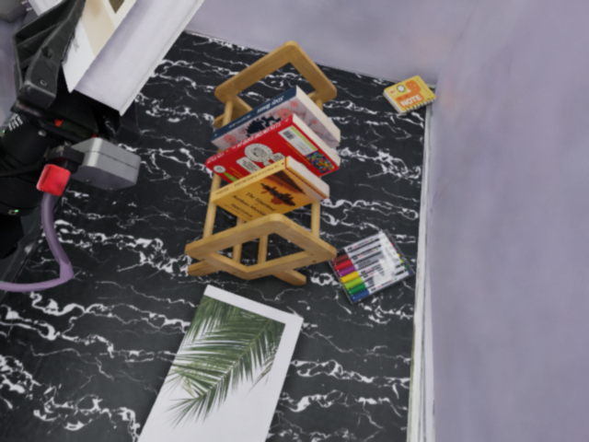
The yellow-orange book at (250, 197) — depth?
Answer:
0.690 metres
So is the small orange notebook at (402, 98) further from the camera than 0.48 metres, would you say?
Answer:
yes
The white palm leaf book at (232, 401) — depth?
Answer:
0.618 metres
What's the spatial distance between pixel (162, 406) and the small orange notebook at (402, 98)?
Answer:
0.836 metres
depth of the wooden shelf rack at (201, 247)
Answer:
0.626 metres
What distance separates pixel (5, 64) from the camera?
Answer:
0.923 metres
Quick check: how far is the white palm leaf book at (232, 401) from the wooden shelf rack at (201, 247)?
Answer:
0.239 metres
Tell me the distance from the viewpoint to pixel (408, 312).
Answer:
0.756 metres
